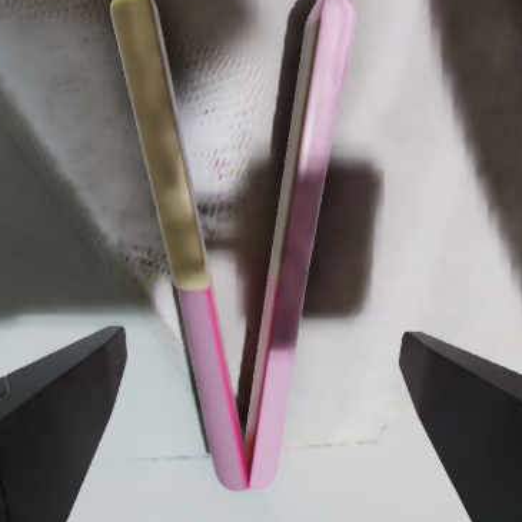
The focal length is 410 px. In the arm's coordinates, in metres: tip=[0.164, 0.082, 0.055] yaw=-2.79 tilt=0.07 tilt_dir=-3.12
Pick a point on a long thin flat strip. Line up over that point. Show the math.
Long thin flat strip: pixel (140, 25)
Spot straight below the gripper: (245, 270)
Gap right in the image ≈ -0.032 m
Gap up in the image ≈ 0.083 m
Image right, in the arm's axes = (cos(yaw), sin(yaw)) = (cos(-2.79), sin(-2.79)) = (-0.939, -0.344)
Image up, in the arm's axes = (-sin(yaw), cos(yaw)) = (0.344, -0.939)
Move = gap right × image right + gap up × image up = -0.032 × (-0.939, -0.344) + 0.083 × (0.344, -0.939) = (0.059, -0.067) m
New position = tip + move = (0.164, 0.082) + (0.059, -0.067) = (0.223, 0.015) m
Distance to move = √(0.059² + (-0.067)²) = 0.089 m
Lined up before the move (within 0.02 m)? 0.089 ≥ 0.02, so no
